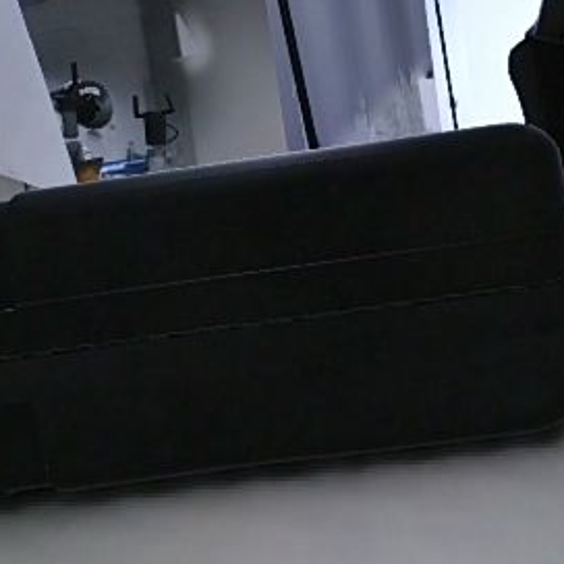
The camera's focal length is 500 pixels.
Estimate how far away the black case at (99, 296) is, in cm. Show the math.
Real size ≈ 5.4 cm
Edge pixels: (84, 182), (124, 482)
Size in pixels = sqrt((124 - 84)^2 + (482 - 182)^2) = 303 px
Distance = focal length * real size / size in pixels = 500 * 5.4 / 303 = 8.9 cm
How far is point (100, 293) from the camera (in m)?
0.085
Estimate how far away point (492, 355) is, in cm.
8.5
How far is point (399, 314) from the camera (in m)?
0.084
